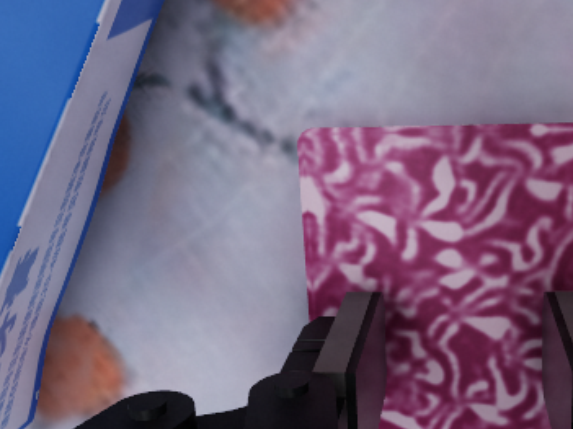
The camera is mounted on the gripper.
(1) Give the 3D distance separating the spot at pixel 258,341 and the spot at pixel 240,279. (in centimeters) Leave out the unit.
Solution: 1.4
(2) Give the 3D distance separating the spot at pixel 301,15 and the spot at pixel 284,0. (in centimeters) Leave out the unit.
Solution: 0.4
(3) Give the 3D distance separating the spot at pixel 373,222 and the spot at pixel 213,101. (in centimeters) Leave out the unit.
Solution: 3.8
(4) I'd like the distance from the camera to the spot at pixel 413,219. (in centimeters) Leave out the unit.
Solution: 15.2
